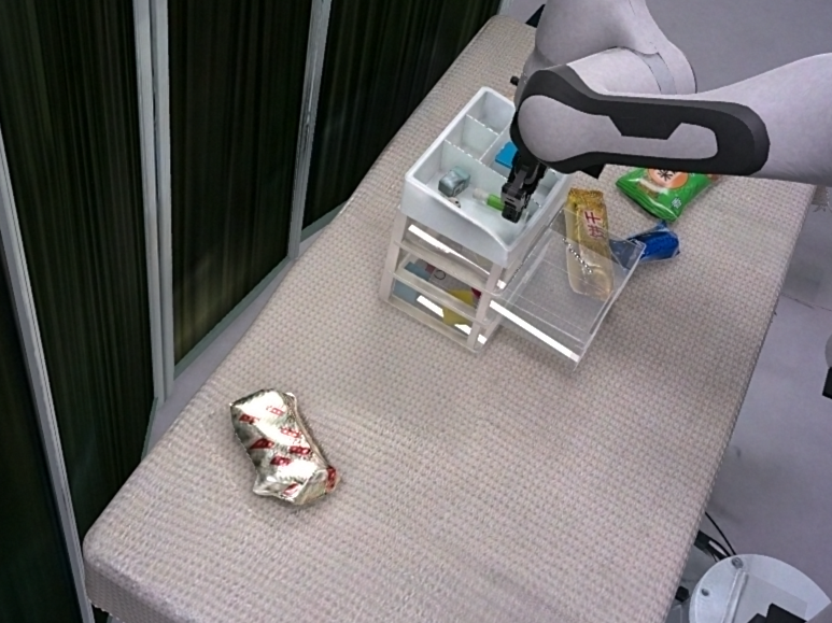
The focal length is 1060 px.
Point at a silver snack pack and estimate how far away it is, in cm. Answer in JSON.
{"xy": [279, 420], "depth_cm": 126.1}
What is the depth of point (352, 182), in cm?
241.9
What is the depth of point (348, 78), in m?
2.116
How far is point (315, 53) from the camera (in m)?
1.964
